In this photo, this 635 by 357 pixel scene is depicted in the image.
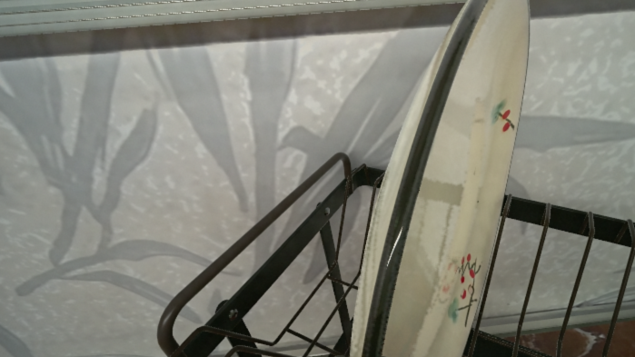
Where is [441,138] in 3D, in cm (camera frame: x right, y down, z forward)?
(4.3, -1.4, 11.3)

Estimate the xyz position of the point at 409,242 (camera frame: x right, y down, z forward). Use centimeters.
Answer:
(3.0, 2.1, 10.7)

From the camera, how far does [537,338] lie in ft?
1.21

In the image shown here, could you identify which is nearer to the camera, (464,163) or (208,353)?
(464,163)

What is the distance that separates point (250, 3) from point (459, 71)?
4.67 inches

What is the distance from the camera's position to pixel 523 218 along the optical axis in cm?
22.7

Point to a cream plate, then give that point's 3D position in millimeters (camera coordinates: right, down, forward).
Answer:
[457, 98], at (52, -29, 120)

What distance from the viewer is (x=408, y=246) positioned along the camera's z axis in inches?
4.22

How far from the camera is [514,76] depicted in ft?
0.56

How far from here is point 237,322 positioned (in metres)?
0.20

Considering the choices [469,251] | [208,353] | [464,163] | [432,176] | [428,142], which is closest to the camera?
[428,142]

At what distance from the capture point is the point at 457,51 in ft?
0.21

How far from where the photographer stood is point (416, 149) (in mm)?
60

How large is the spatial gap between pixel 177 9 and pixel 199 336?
0.532 ft

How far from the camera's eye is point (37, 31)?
19.5 centimetres

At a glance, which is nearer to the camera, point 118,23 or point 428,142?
point 428,142

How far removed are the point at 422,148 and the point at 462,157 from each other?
0.322ft

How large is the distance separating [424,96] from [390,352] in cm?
8.9
